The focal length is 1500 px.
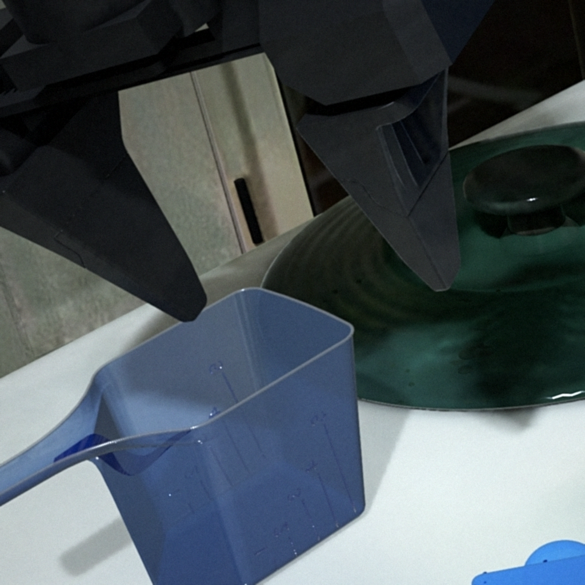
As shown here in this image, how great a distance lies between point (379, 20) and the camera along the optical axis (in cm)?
31.1

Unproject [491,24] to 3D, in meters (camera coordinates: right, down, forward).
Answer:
(0.294, -0.395, 2.216)

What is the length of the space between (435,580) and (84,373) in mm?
230

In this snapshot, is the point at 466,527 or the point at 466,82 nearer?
the point at 466,527

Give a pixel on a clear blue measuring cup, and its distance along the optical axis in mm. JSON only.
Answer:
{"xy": [228, 468], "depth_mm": 450}

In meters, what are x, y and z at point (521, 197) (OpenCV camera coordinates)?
(0.091, -0.037, 0.594)

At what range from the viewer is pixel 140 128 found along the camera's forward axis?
1.88 metres

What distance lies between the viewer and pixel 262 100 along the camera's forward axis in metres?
1.96

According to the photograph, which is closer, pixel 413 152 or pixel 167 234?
pixel 413 152

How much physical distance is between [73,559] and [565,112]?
1.205 feet

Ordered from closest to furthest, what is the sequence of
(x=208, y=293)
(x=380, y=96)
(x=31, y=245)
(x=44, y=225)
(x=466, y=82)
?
(x=380, y=96), (x=44, y=225), (x=208, y=293), (x=31, y=245), (x=466, y=82)

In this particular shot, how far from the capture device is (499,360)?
1.782 feet

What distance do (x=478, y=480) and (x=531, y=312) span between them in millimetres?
87

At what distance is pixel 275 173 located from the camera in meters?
2.00

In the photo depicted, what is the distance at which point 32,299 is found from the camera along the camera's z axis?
1.89 m

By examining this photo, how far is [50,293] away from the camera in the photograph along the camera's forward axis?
1897 mm

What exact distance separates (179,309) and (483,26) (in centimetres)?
183.5

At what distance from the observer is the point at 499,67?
2.24 m
